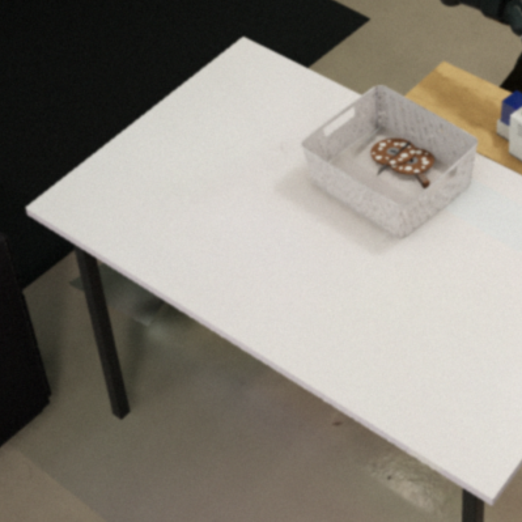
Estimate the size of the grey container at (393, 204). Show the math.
Actual size ≈ 36.5 cm
Opposite edges: (328, 120), (455, 199)
Size in pixels = √((455 - 328)² + (199 - 120)²) = 150 px
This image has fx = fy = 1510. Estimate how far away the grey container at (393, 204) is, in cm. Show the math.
Distance from the camera = focal length · actual size / size in pixels = 1510 · 36.5 / 150 = 367.4 cm
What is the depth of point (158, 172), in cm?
374.0
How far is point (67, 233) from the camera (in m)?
3.596
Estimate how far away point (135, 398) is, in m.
4.177
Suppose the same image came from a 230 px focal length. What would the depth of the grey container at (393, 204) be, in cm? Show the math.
Distance from the camera = focal length · actual size / size in pixels = 230 · 36.5 / 150 = 56.0 cm
